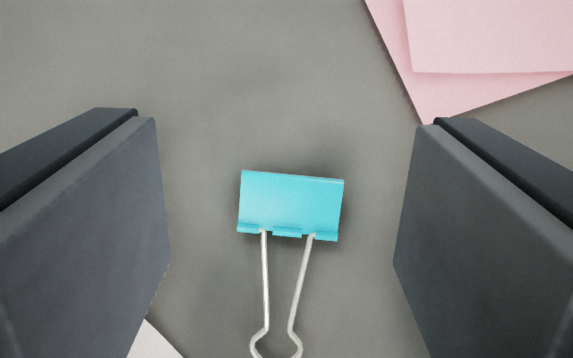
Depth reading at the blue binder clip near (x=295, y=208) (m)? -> The distance from the camera to the blue binder clip near (x=295, y=208) is 0.090 meters.
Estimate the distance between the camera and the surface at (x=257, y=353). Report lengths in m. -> The scene depth at the surface at (x=257, y=353) is 0.089 meters.
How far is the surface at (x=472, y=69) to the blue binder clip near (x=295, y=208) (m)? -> The real-world distance between the surface at (x=472, y=69) and the blue binder clip near (x=295, y=208) is approximately 0.062 meters.
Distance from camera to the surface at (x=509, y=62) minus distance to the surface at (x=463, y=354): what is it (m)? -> Along the optical axis, the surface at (x=509, y=62) is offset behind the surface at (x=463, y=354) by 0.062 meters.
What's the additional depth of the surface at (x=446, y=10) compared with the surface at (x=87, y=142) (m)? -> The surface at (x=446, y=10) is farther from the camera than the surface at (x=87, y=142) by 0.061 meters.
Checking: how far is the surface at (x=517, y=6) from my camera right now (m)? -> The scene depth at the surface at (x=517, y=6) is 0.108 meters.
